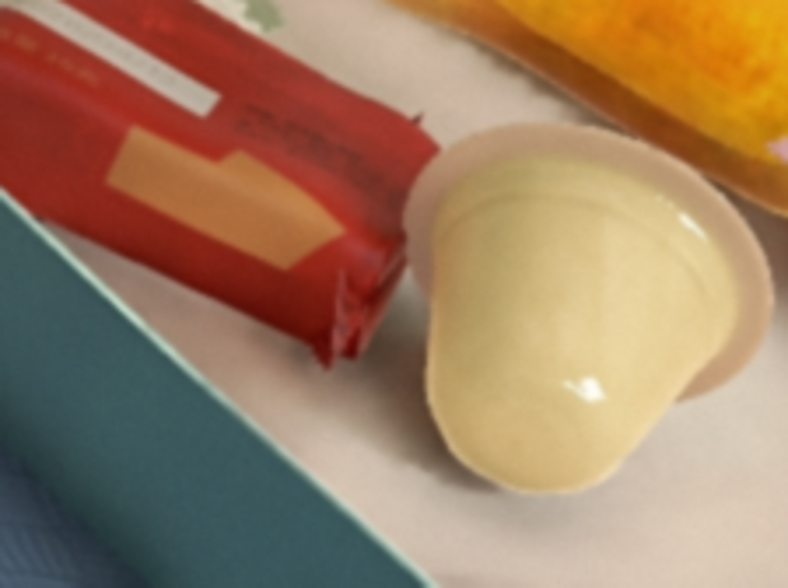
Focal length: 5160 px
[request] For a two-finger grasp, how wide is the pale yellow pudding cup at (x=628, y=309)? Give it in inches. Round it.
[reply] Around 2 inches across.
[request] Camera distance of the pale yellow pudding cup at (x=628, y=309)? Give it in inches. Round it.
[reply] Its depth is about 26 inches.
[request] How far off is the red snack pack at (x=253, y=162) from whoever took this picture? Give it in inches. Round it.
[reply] It's roughly 27 inches from the lens.
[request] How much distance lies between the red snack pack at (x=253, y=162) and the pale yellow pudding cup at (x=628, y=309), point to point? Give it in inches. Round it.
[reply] Looks like 2 inches.
